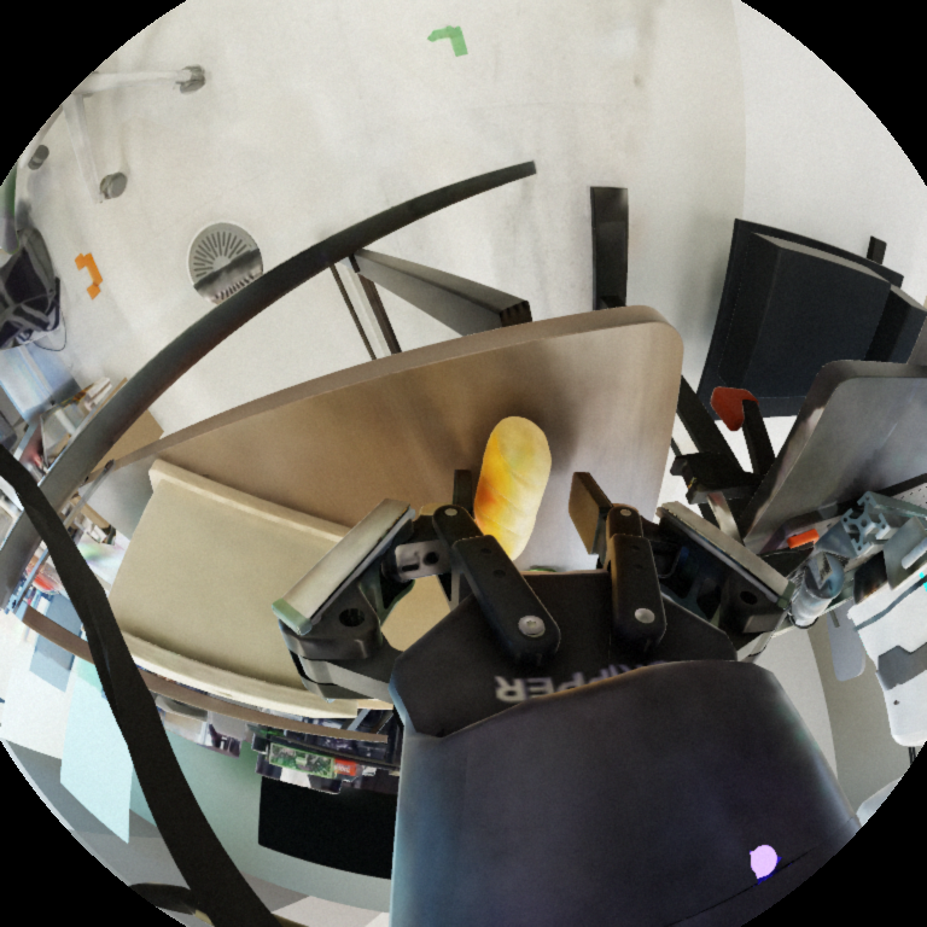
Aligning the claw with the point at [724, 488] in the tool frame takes 19.7 centimetres to the right and 4.5 centimetres down.
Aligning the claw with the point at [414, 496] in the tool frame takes 5.2 centimetres to the left and 1.5 centimetres down.
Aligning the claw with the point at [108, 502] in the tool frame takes 32.4 centimetres to the left and 3.5 centimetres down.
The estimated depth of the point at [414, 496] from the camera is 19.4 centimetres.
